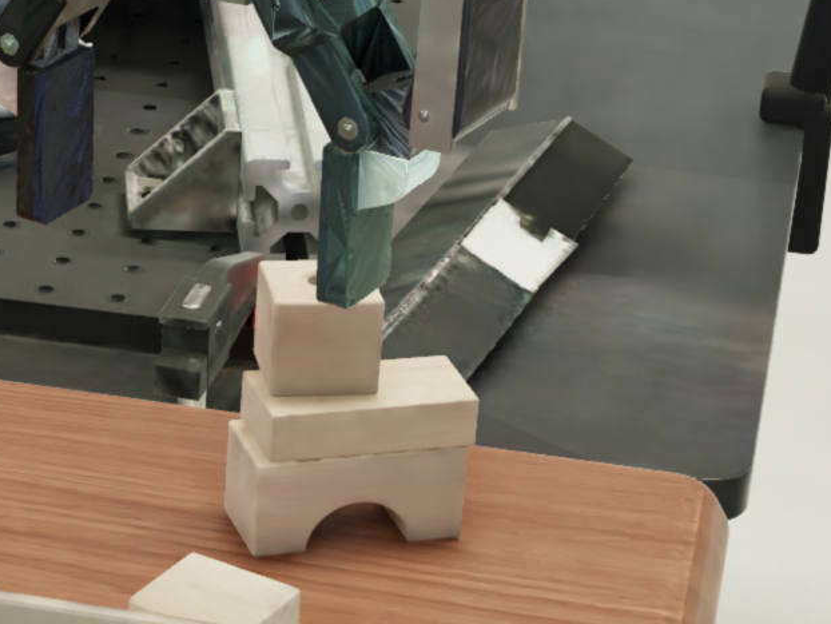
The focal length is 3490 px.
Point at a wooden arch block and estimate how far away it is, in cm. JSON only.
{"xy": [420, 492], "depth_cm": 97.3}
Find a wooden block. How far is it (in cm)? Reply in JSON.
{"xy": [417, 392], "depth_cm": 96.9}
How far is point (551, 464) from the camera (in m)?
1.028
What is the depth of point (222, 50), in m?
1.337
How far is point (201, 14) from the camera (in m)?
1.469
